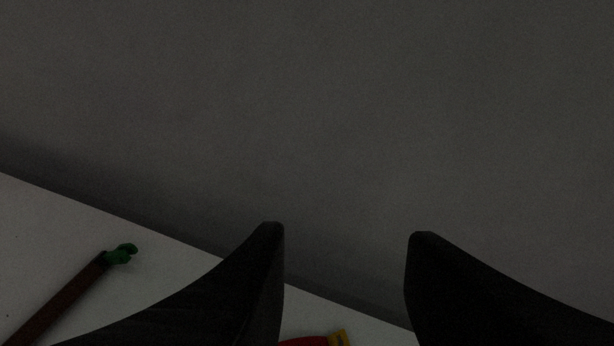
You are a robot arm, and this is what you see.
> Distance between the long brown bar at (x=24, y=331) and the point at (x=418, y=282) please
about 558 millimeters
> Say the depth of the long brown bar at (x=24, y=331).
about 463 millimeters
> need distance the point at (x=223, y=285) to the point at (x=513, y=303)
about 49 millimeters
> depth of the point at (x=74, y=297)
about 511 millimeters
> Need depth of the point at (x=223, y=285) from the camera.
about 63 millimeters
